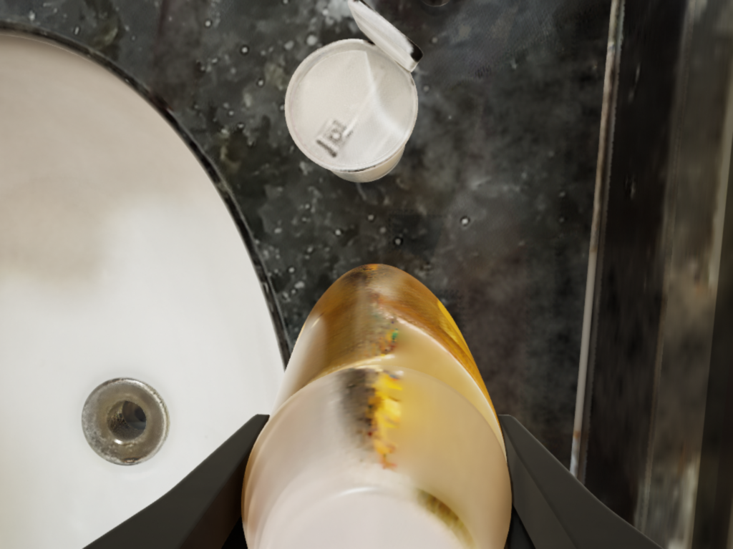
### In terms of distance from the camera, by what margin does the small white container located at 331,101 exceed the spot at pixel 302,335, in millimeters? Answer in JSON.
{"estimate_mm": 33}

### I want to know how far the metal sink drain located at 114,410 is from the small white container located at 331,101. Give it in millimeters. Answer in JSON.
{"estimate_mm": 319}

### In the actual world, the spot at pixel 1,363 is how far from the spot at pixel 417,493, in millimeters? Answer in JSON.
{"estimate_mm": 386}

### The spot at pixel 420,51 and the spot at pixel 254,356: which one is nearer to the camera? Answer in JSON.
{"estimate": "spot at pixel 420,51"}

